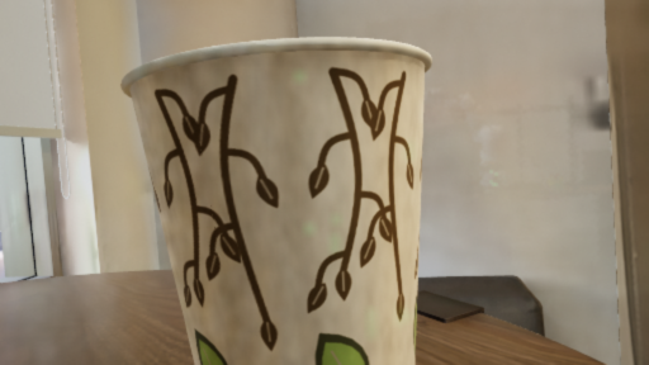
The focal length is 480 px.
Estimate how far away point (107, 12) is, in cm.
152.5
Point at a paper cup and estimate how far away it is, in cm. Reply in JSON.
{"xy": [263, 194], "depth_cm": 10.7}
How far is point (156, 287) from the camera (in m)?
0.391
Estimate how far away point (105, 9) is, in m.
1.519
